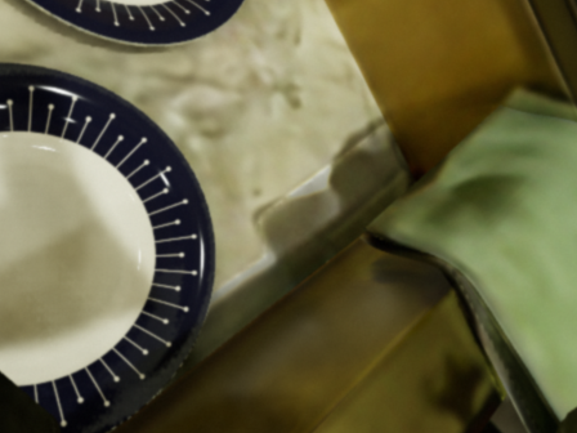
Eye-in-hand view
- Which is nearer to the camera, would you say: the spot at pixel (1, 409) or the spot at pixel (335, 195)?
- the spot at pixel (1, 409)
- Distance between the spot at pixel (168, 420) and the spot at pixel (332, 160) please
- roughly 17.6cm
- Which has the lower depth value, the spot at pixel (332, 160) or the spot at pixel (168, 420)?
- the spot at pixel (168, 420)
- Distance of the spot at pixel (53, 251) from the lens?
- roughly 22.3cm
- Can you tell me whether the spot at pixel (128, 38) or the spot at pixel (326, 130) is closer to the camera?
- the spot at pixel (128, 38)
